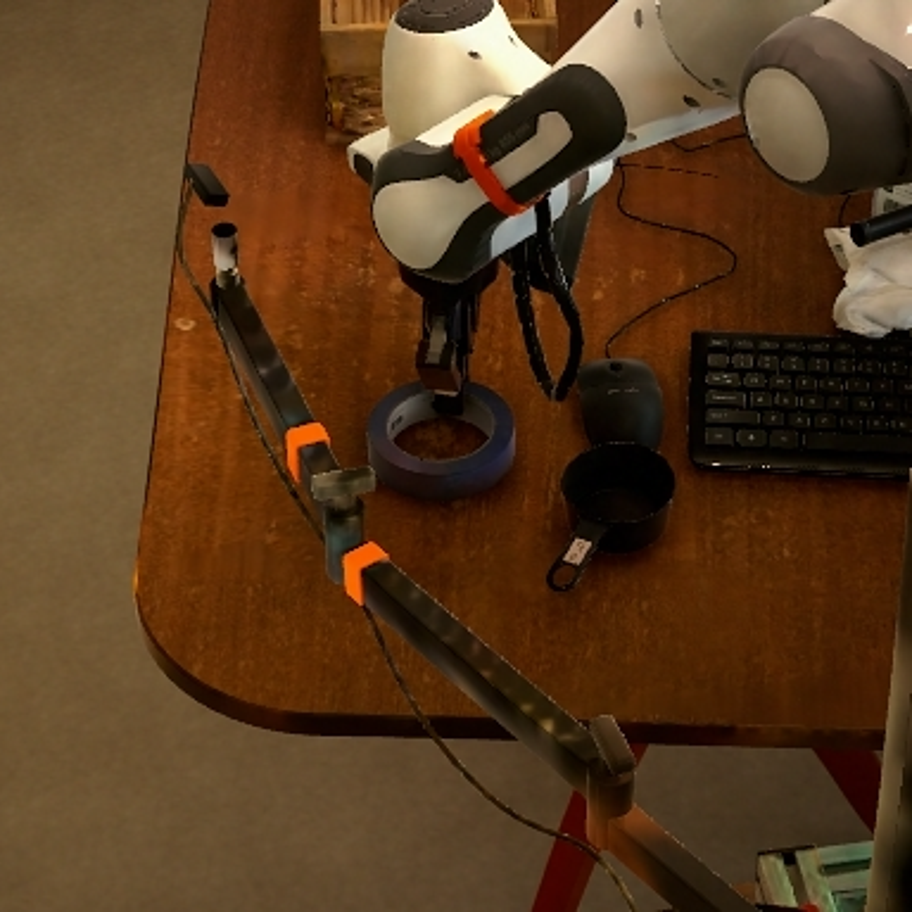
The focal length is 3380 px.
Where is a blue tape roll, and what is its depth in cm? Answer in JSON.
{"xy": [495, 457], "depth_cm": 247.1}
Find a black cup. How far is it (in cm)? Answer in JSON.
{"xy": [632, 497], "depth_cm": 247.6}
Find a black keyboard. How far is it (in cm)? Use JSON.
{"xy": [827, 409], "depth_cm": 251.8}
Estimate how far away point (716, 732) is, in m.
2.315
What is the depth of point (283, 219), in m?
2.731
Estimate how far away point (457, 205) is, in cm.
220.6
